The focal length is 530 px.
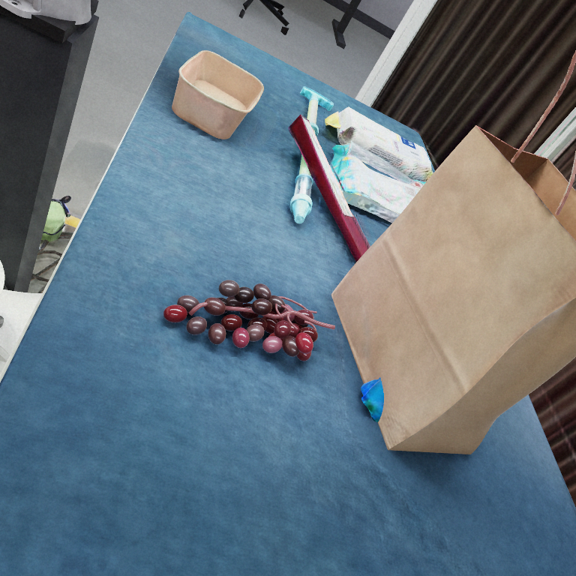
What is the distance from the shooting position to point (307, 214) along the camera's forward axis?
76.8cm

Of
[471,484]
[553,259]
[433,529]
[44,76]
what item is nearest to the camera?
[553,259]

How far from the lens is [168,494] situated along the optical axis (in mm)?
390

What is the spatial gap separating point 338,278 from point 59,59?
53.9cm

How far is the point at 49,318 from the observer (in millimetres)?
445

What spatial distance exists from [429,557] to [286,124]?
72.9cm

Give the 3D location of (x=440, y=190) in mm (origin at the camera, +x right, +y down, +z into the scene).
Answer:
(152, -97, 531)

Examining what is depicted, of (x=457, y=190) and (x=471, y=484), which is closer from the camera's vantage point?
(x=457, y=190)

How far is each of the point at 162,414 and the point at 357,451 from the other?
18.9 centimetres

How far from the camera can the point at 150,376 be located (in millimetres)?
452

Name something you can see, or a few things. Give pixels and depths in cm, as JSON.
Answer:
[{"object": "light brown paper bowl", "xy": [204, 97], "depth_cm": 75.3}, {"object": "dark red grapes", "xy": [289, 325], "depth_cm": 53.3}, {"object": "blue pouch", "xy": [376, 394], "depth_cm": 54.2}, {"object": "brown paper bag", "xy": [481, 229], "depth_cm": 47.8}, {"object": "dark red long box", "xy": [313, 157], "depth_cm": 80.6}]

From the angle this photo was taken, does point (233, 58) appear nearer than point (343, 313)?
No

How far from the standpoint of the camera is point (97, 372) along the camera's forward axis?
0.431m

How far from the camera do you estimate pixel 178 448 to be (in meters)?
0.419

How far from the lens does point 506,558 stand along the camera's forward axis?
1.645 ft

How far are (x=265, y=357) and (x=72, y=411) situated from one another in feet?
0.634

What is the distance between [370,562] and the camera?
0.430 metres

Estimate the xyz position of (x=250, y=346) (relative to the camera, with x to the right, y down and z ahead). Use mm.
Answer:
(-37, 58, 533)
